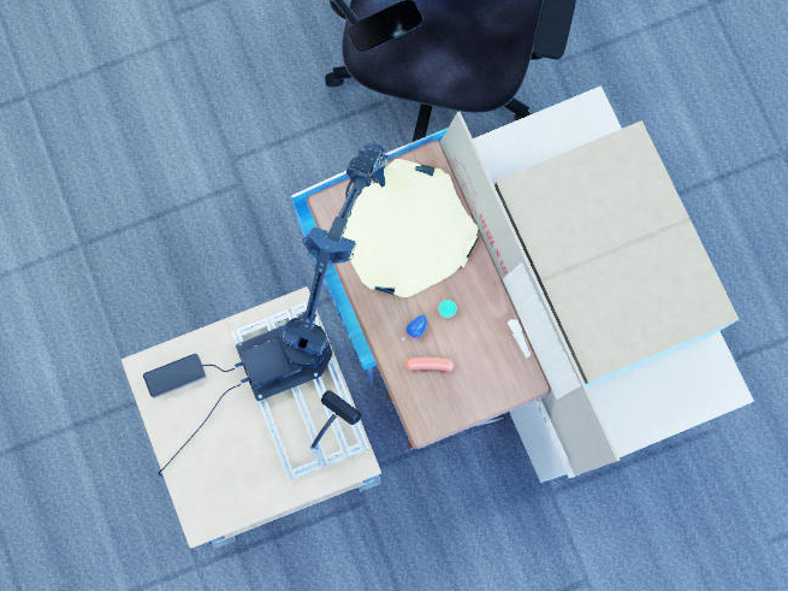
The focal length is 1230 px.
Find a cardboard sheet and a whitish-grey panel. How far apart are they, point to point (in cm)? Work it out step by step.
Cardboard sheet: pixel (501, 238), depth: about 281.6 cm
Whitish-grey panel: pixel (522, 290), depth: about 279.2 cm
Gap in the image plane: about 12.8 cm
Depth gap = 281.6 - 279.2 = 2.4 cm
Total distance = sqrt(gap in the image plane^2 + depth gap^2) = sqrt(12.8^2 + 2.4^2) = 13.0 cm
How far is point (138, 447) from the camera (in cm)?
352.4
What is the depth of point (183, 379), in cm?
289.5
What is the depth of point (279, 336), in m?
2.86
